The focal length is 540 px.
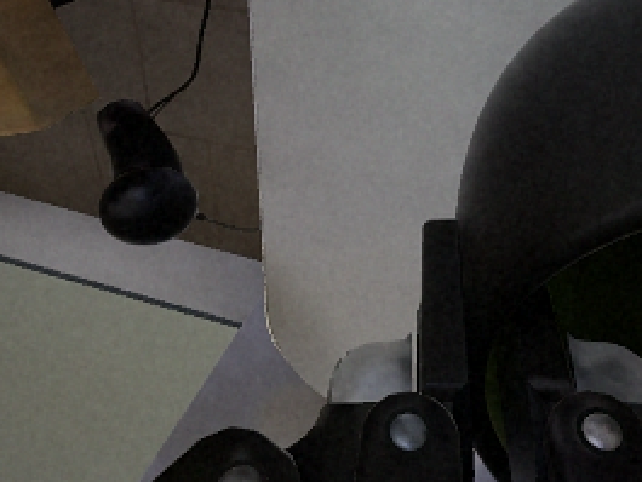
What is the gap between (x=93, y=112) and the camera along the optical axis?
4.376ft

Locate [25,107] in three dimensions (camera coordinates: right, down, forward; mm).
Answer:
(-95, -46, 199)

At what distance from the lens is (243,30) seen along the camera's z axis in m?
1.058

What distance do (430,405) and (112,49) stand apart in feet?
4.226

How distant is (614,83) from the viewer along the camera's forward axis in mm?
69

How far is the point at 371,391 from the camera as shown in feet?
0.248

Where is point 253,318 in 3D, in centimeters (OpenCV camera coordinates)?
(-12.8, 15.4, 120.5)

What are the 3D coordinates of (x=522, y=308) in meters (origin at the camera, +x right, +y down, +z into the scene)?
(0.030, 0.010, 0.078)

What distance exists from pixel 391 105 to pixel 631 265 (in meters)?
0.109

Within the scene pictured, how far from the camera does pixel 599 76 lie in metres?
0.073

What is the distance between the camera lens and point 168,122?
4.170 feet

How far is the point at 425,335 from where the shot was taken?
0.257 ft

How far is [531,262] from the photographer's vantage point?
0.216ft

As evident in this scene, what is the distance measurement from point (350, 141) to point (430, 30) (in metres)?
0.061

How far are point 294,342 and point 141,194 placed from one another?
0.504 feet

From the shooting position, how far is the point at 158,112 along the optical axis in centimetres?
125.9
